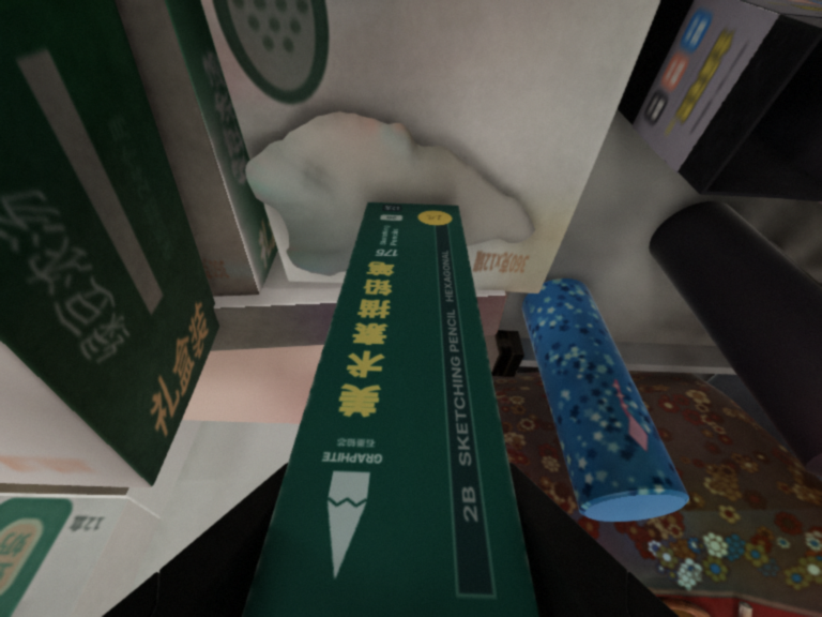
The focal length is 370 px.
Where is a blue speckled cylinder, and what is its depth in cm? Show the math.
Location: (576, 364)
Edge pixels: (554, 423), (634, 384)
Size in pixels = sqrt((634 - 554)^2 + (423 - 384)^2) = 89 px
Physical size: about 6.3 cm
Distance from the camera = focal length * physical size / size in pixels = 370 * 6.3 / 89 = 26.2 cm
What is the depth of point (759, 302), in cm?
22.1
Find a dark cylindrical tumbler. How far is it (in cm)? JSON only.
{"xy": [779, 318], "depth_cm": 21.0}
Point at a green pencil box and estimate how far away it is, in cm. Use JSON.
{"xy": [383, 444], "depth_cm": 8.5}
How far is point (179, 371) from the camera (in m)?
0.229
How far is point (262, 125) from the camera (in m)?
0.193
